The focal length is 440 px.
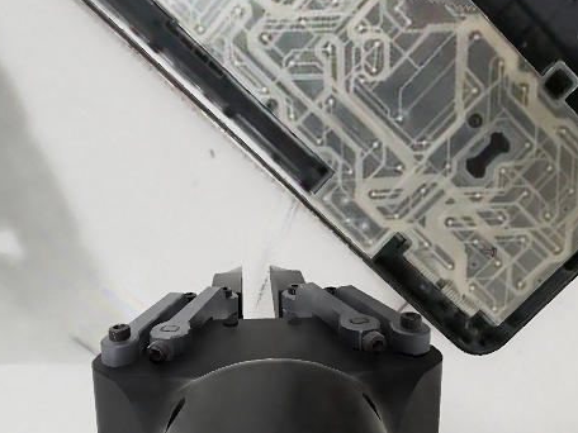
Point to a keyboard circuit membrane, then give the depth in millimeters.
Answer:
[380, 79], 242 millimeters

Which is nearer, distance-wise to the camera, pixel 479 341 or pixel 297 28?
pixel 297 28

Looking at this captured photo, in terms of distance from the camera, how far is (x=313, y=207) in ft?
0.83

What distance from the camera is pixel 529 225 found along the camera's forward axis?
26.6cm

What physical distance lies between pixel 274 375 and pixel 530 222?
0.756ft

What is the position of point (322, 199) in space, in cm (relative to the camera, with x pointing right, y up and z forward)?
(1.8, 1.0, 25.0)

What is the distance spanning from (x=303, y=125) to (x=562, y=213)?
157 millimetres

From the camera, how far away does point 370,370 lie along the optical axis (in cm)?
11.1

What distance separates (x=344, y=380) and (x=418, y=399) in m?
0.03

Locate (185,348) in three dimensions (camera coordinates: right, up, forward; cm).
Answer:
(-2.8, -3.5, 11.7)

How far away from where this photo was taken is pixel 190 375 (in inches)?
4.20

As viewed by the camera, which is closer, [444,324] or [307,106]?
[307,106]

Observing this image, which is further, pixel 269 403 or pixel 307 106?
pixel 307 106

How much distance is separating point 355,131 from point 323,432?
19.5cm

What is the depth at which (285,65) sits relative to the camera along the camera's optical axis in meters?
0.23

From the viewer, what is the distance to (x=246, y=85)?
9.22 inches

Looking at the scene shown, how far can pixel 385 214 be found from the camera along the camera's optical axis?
0.26 metres

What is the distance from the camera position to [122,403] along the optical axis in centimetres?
10.3
